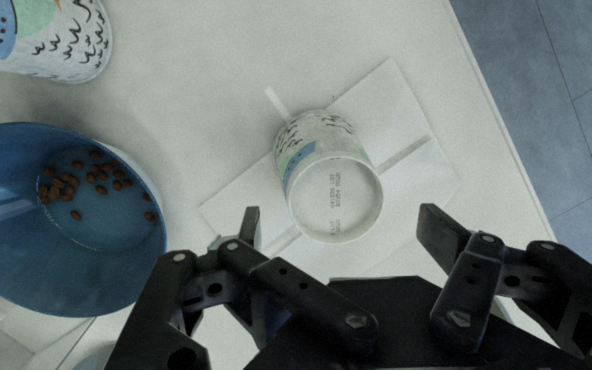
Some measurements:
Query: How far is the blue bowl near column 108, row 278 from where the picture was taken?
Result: From the viewpoint of this photo, the blue bowl near column 108, row 278 is 293 mm away.
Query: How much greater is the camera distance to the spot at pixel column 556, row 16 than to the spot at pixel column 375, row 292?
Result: The depth of the spot at pixel column 556, row 16 exceeds that of the spot at pixel column 375, row 292 by 945 mm.
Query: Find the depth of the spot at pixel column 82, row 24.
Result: The distance from the camera to the spot at pixel column 82, row 24 is 220 mm.
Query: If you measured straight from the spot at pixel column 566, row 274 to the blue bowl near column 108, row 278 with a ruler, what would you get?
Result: The segment joining the spot at pixel column 566, row 274 and the blue bowl near column 108, row 278 has a length of 342 mm.
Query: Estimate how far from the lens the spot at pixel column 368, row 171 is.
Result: Looking through the camera, the spot at pixel column 368, row 171 is about 185 mm away.
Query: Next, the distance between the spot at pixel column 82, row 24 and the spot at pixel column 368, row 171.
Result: The straight-line distance between the spot at pixel column 82, row 24 and the spot at pixel column 368, row 171 is 234 mm.
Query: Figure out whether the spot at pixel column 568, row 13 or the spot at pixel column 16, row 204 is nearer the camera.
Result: Checking the spot at pixel column 16, row 204 against the spot at pixel column 568, row 13, the one with less depth is the spot at pixel column 16, row 204.
